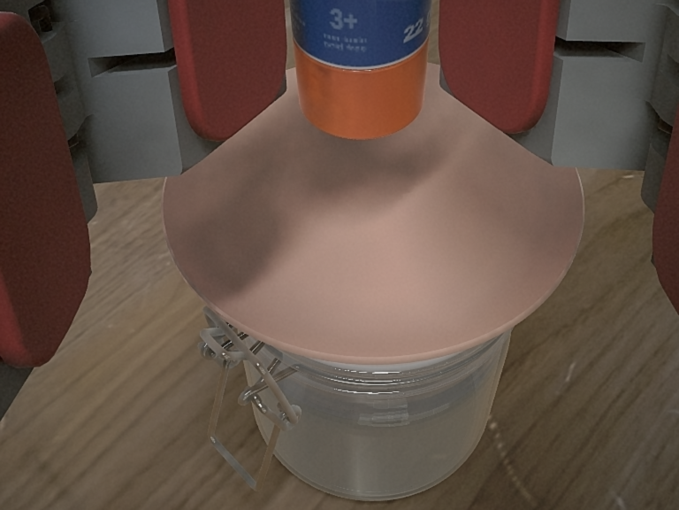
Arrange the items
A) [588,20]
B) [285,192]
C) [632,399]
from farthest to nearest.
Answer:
[632,399] > [285,192] > [588,20]

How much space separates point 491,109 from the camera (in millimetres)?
119

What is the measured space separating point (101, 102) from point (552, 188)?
11.6 cm

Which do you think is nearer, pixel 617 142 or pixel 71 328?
pixel 617 142

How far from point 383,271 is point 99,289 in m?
0.153

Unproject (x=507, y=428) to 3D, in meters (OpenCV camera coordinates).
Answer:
(0.055, 0.057, 0.250)

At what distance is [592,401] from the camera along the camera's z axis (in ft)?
0.841

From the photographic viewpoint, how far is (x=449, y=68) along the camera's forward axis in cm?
12.9

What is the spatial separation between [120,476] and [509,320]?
0.481ft

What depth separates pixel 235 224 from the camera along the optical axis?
0.605 feet

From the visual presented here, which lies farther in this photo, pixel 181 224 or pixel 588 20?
pixel 181 224

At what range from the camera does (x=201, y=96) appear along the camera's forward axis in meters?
0.108

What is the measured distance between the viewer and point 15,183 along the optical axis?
0.067m

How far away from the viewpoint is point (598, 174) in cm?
32.5

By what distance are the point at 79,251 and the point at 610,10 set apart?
0.072 metres

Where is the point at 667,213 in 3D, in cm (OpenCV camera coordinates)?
(3.4, -0.4, 7.9)

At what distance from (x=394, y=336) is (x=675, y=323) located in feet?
0.523

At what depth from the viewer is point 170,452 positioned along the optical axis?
0.809 ft

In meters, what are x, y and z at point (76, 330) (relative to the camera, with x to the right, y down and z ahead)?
(-0.095, 0.027, 0.277)

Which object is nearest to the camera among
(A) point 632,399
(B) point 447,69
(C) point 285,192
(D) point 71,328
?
(B) point 447,69

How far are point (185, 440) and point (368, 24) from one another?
163mm

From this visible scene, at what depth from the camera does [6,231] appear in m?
0.065
